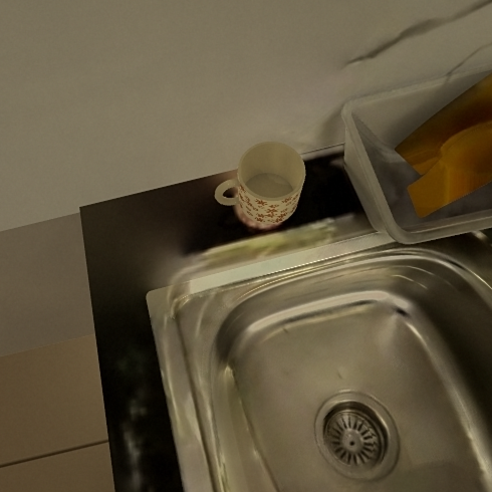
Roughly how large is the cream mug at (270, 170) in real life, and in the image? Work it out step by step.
Actual span ≈ 10.6 cm
Edge pixels: (247, 216), (284, 143)
Span in the image = √((284 − 247)² + (216 − 143)²) = 82 px
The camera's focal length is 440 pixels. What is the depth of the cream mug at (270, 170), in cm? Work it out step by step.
Distance from the camera = focal length × actual span / span in the image = 440 × 10.6 / 82 = 56.9 cm
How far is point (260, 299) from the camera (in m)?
0.59
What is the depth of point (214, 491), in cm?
46.4
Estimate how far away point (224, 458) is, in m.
0.49
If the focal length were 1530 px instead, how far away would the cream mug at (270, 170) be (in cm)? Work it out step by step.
Distance from the camera = focal length × actual span / span in the image = 1530 × 10.6 / 82 = 197.8 cm
